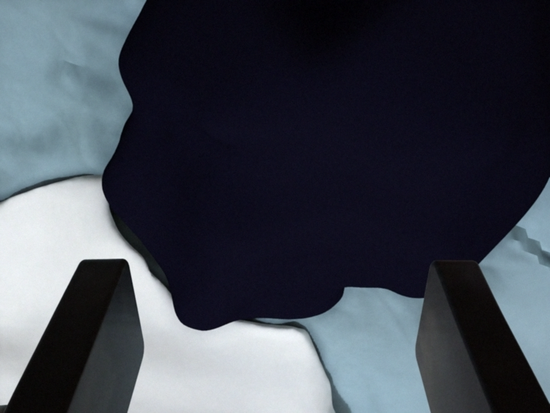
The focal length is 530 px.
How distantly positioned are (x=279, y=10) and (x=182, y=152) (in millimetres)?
94

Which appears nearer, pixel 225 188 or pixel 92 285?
pixel 92 285

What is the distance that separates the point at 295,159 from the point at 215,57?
5.9 centimetres

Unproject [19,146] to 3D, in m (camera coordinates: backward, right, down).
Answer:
(-0.353, -0.170, -0.039)

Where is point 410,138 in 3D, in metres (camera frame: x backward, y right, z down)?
(-0.242, 0.062, -0.031)

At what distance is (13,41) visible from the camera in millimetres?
320

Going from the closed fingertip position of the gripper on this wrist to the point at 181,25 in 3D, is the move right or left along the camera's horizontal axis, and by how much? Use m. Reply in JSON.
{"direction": "left", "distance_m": 0.043}

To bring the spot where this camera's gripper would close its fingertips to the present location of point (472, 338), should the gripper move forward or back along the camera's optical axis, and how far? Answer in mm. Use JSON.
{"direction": "back", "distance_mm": 24}

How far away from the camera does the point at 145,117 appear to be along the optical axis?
0.290 meters

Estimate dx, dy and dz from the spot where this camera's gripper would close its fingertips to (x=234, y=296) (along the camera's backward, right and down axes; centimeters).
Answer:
(-22.7, -2.5, 3.8)

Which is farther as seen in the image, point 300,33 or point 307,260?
point 307,260

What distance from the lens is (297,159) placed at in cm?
25.1

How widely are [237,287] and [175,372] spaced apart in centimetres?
11.6

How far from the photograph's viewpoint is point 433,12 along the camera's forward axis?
0.753 ft

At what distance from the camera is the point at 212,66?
23.1 centimetres

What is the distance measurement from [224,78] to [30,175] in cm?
19.5

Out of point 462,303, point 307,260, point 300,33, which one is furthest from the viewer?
point 307,260

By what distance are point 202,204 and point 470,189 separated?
138 millimetres

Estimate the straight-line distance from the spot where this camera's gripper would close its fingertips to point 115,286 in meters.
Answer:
0.028

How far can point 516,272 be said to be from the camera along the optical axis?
14.61 inches

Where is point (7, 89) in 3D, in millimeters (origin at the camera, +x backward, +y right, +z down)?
(-339, -170, -74)

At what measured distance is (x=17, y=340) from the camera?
377 mm

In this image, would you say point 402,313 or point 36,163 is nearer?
point 36,163

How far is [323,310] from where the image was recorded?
36.9 centimetres

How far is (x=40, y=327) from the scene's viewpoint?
37.4 cm

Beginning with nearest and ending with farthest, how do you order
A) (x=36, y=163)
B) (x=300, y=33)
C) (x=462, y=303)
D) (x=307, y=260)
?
(x=462, y=303)
(x=300, y=33)
(x=307, y=260)
(x=36, y=163)

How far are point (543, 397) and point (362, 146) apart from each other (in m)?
0.192
